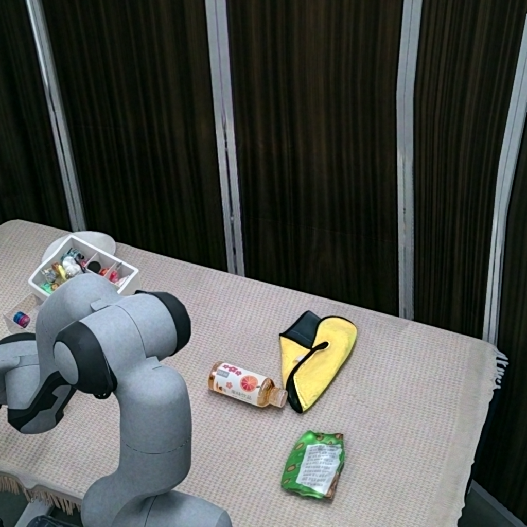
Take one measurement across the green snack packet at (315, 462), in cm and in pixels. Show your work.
Actual size ≈ 11.1 cm
Opposite edges: (290, 454), (339, 470)
Size in the image = √((339 - 290)² + (470 - 454)²) = 52 px
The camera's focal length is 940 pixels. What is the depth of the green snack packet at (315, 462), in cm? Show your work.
Depth = focal length × actual size / size in the image = 940 × 11.1 / 52 = 200.7 cm
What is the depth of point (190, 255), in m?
3.018
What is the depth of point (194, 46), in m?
2.404
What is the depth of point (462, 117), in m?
2.046
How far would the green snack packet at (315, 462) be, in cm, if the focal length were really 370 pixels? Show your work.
Depth = focal length × actual size / size in the image = 370 × 11.1 / 52 = 79.0 cm
